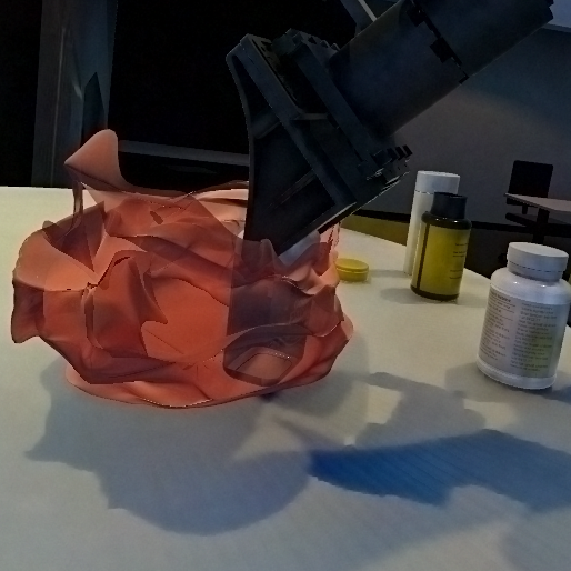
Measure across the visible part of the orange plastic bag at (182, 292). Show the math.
Physical size: about 19.6 cm
Opposite edges: (29, 235), (340, 352)
Size in the image = sqrt((340 - 29)^2 + (352 - 235)^2) = 332 px
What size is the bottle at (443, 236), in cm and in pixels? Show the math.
Physical size: about 11.0 cm
Opposite edges: (433, 299), (451, 193)
Size in the image = sqrt((451 - 433)^2 + (299 - 193)^2) = 108 px
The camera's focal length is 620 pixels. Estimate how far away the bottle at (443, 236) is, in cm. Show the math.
Distance from the camera = focal length * physical size / size in the image = 620 * 11.0 / 108 = 63.1 cm
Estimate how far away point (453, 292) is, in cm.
61.6
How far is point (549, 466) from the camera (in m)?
0.34
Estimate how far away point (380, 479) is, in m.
0.31
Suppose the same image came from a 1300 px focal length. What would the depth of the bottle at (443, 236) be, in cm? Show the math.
Distance from the camera = focal length * physical size / size in the image = 1300 * 11.0 / 108 = 132.4 cm
